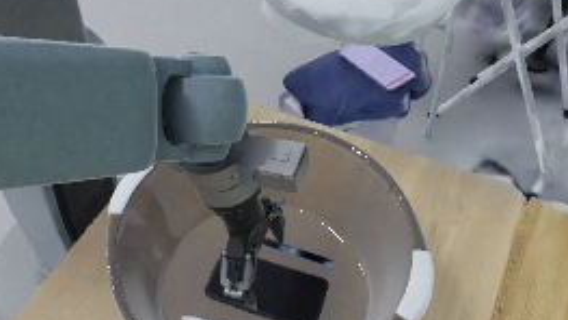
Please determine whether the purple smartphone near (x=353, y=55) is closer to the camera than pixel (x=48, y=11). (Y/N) N.
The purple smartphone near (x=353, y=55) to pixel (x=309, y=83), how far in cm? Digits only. 11.2
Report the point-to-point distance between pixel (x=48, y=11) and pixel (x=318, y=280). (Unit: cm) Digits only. 51.4
